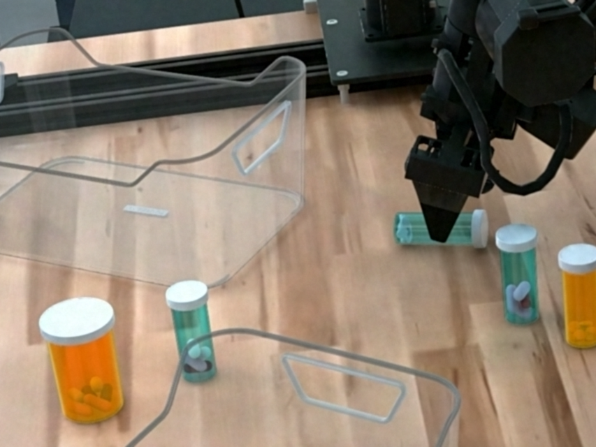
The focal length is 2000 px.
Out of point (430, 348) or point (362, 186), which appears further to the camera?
point (362, 186)

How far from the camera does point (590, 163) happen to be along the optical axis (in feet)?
4.820

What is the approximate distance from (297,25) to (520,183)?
0.370 metres

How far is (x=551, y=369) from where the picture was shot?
1238 mm

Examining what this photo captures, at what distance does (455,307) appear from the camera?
4.311 feet

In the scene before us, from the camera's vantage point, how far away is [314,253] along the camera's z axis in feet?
4.582

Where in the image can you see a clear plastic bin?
(158,216)

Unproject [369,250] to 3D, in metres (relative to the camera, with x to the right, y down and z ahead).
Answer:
(0.050, 0.019, 1.393)

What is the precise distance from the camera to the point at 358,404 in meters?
1.227

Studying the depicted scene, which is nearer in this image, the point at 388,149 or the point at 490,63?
the point at 490,63

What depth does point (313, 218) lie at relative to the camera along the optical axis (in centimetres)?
144.1

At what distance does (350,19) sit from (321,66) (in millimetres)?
82

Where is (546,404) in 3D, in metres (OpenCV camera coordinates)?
(0.150, 0.109, 1.206)

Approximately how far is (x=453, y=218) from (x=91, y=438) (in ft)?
0.947

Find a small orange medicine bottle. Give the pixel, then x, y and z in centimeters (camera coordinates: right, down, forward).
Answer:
[589,312], at (18.1, 5.5, 124.1)

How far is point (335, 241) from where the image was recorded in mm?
1409

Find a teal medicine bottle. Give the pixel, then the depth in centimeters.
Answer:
[517,306], 127.7 centimeters

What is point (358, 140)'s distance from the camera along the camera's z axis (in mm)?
1545

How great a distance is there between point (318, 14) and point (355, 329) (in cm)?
53.2

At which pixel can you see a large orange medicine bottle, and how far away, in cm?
(99, 374), 122.6 cm

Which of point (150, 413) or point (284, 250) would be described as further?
point (284, 250)
